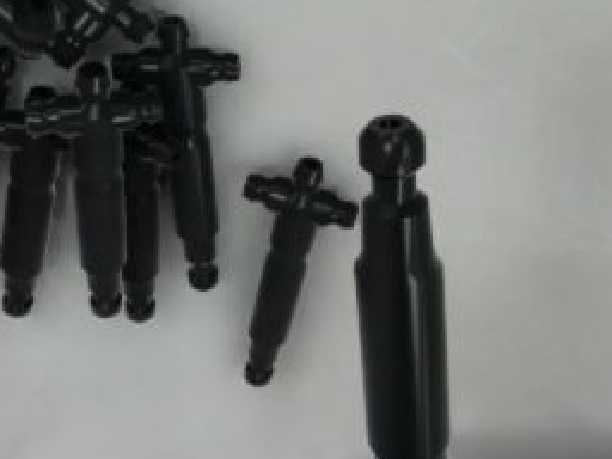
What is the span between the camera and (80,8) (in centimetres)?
18.9

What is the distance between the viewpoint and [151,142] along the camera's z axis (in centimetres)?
20.1

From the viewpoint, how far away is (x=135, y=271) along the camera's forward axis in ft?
0.741

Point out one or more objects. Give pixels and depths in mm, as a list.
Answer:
- black connector (398, 352): 104 mm

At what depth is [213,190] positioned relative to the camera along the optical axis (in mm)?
215

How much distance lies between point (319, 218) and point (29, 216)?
54 millimetres

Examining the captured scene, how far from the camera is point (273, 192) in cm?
20.9

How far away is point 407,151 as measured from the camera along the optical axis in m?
0.095

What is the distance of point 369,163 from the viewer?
9.6cm

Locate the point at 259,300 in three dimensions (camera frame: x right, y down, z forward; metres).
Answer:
(-0.008, 0.014, 0.226)

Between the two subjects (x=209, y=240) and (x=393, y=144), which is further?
(x=209, y=240)

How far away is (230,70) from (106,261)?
0.043 m

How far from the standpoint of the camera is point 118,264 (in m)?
0.217

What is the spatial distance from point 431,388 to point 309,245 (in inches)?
4.34

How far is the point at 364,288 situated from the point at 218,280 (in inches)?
5.08

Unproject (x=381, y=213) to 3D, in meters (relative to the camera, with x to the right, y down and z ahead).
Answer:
(0.007, -0.001, 0.098)
